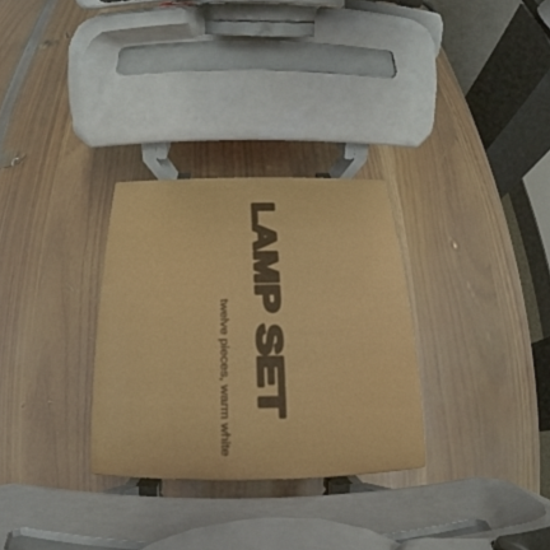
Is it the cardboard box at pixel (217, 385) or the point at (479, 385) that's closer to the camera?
cardboard box at pixel (217, 385)

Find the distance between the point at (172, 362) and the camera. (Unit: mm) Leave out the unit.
178

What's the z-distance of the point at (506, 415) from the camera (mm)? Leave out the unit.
281

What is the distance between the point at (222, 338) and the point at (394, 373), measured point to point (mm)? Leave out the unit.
80

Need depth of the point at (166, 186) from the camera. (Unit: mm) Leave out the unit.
217

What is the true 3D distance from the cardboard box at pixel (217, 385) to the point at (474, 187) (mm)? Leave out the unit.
301

